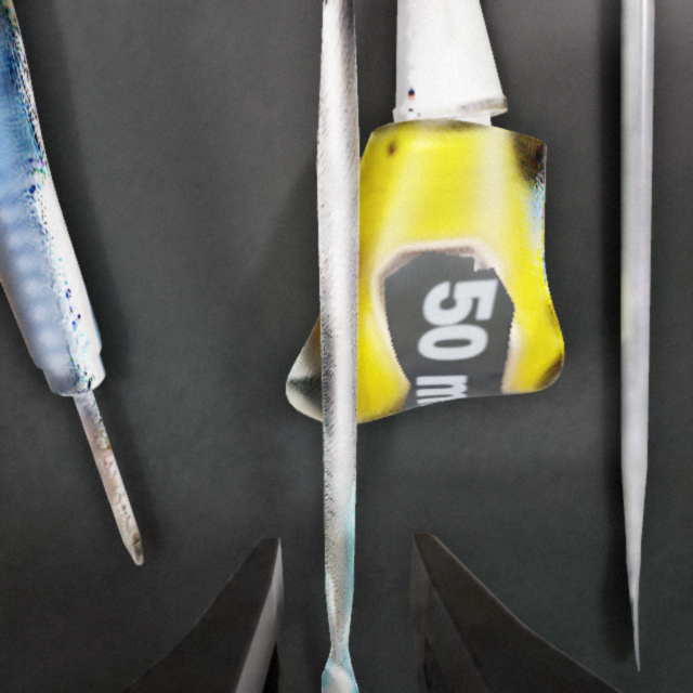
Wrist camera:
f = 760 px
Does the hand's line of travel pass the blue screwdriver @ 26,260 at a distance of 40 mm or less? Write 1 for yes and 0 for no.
0
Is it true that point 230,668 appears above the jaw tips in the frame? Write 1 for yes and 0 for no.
0
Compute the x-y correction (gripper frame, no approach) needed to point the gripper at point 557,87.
31 mm right, 67 mm up
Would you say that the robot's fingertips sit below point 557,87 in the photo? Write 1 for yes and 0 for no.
1
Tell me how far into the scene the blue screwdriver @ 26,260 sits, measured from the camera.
About 104 mm
